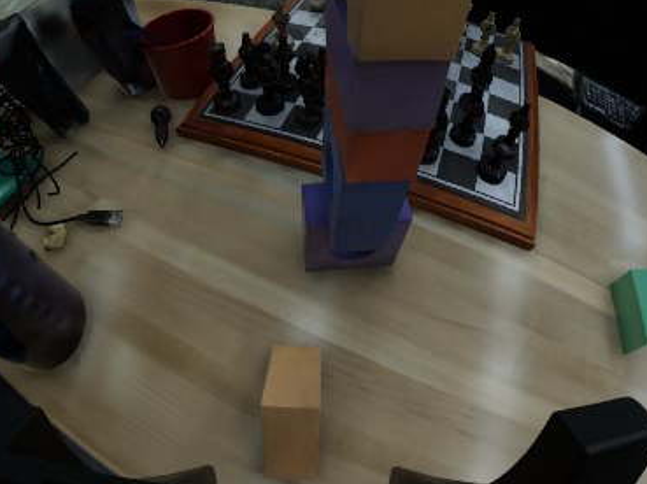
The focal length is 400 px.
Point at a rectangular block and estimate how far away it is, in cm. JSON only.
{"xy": [298, 444], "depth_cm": 24.6}
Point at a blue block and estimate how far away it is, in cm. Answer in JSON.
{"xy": [379, 207], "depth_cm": 21.2}
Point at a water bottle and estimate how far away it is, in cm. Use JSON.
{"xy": [25, 304], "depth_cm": 22.9}
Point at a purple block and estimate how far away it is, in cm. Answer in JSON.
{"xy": [390, 106], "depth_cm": 14.3}
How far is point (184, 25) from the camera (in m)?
0.410
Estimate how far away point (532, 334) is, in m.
0.297
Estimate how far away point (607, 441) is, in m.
0.040
